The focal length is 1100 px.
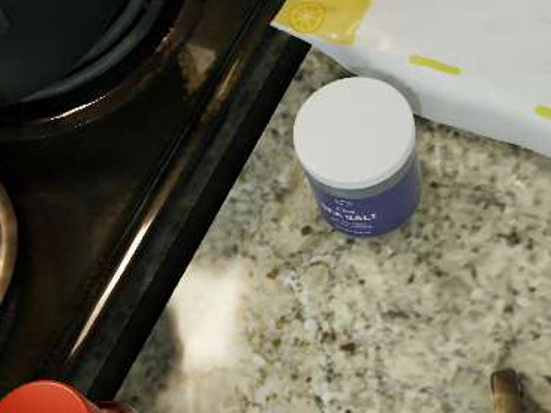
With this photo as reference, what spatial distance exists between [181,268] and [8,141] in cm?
13.3

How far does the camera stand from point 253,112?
70.3cm

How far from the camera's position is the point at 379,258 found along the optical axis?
2.169 feet

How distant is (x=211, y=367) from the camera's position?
0.652 m

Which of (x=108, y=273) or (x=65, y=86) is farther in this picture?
(x=65, y=86)

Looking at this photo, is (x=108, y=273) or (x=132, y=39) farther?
(x=132, y=39)

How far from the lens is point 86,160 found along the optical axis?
670mm

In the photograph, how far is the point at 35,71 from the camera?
657 millimetres

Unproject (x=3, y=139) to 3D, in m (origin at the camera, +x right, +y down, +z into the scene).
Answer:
(-0.168, -0.041, 0.686)

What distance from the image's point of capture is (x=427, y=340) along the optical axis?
2.075 ft

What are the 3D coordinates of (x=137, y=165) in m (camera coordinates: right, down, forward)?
(-0.083, -0.025, 0.661)

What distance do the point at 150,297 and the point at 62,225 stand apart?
6.7 cm

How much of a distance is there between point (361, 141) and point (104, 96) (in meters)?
0.174

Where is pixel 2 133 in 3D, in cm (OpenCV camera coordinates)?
(-16.9, -4.5, 68.7)

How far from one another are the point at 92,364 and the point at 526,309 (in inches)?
9.74

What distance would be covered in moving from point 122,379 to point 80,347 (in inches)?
2.57

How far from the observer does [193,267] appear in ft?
2.243

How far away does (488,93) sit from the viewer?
63.6cm

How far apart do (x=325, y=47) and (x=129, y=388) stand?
23.9 centimetres

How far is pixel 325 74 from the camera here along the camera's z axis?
727 millimetres

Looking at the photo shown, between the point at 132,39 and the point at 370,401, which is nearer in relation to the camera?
the point at 370,401
